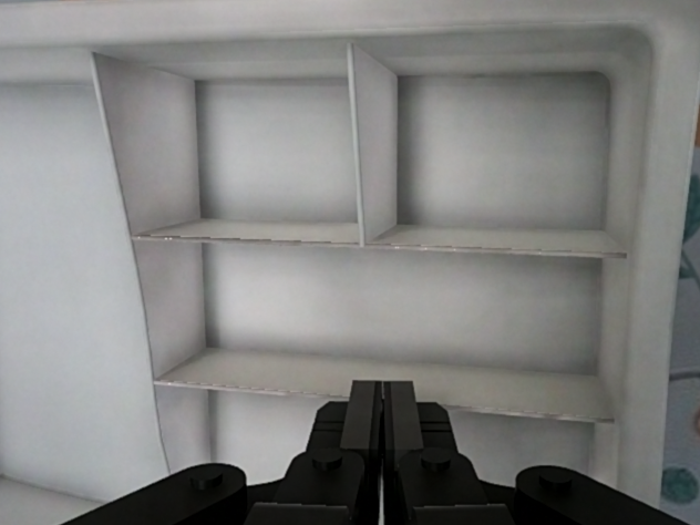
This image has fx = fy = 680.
### Give me the range from the camera to the point at <388, 428>. (Unit: mm) Return JSON.
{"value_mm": 125}

### Calculate the distance from the point at <631, 292> to the point at <181, 342>. (Unit: mm) Return JSON.
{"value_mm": 123}

### How much is the distance from the point at <526, 132> to the point at <399, 451> (mm)? Return JSON.
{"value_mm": 96}

### How far is the point at <181, 342> from me, looking through this camera (mm)? Return JSON.
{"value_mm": 196}

### From the viewpoint of this shot, is the point at <631, 292> under 200 millimeters away? Return JSON.
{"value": true}

### Give me the depth of the point at <117, 332>. (Unit: mm) Return JSON.
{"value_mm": 218}

### What's the distance to the point at <526, 132> from the camera position (mm)? Return JSON.
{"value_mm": 174}

### Which of these is closer to the viewer: the point at <457, 515> or the point at <399, 451>? Return JSON.
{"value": "point at <457, 515>"}

